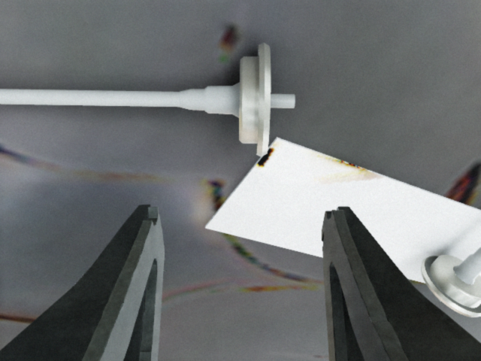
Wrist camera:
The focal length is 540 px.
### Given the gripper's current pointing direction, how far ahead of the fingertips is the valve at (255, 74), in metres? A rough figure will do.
0.04 m from the fingertips.

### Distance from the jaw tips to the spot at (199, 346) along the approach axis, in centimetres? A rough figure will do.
About 6 cm, forward only.

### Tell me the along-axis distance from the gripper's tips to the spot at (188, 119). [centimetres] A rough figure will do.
Approximately 6 cm.

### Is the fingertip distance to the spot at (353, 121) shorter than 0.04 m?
no

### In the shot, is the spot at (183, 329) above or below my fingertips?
In the shot, the spot at (183, 329) is below the fingertips.

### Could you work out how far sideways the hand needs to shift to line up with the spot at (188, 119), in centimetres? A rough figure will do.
2 cm left.

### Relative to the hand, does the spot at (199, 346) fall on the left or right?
Hmm, left.

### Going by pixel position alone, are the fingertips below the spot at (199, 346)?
No.

